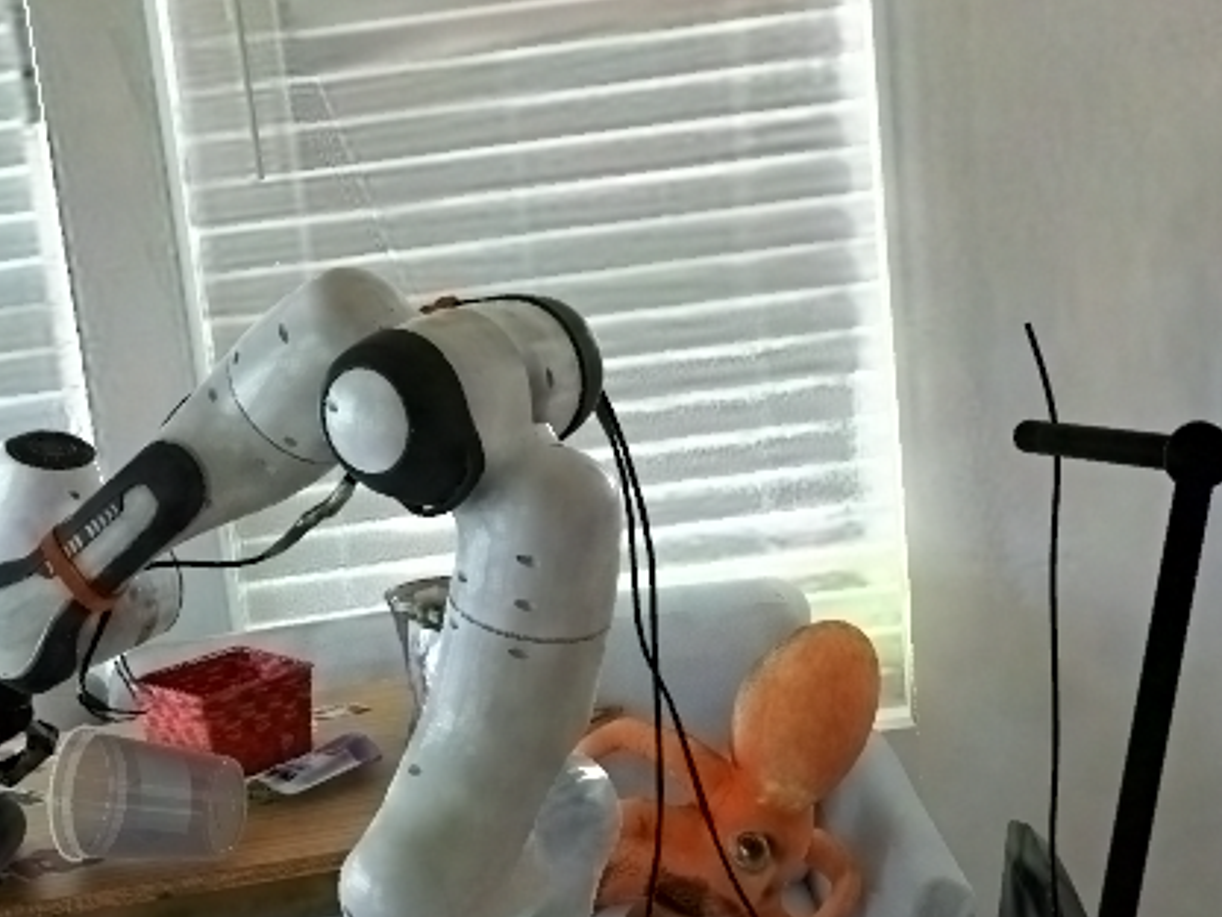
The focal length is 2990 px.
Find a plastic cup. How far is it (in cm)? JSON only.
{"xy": [121, 780], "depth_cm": 248.8}
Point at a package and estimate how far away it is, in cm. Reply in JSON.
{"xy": [356, 750], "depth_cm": 268.2}
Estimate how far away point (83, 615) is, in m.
2.14
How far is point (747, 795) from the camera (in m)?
3.45
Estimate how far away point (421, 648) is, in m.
2.73
